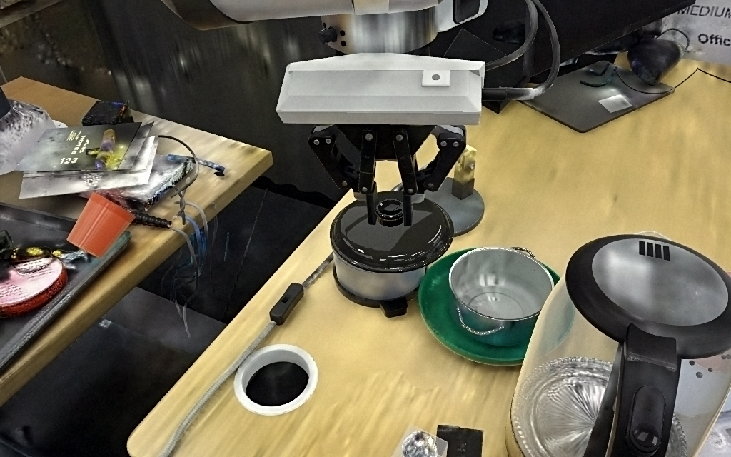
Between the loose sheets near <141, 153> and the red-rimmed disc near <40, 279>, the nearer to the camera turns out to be the red-rimmed disc.
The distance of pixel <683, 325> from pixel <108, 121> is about forty-two inches.
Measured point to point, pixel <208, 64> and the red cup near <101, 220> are fifty-two inches apart.
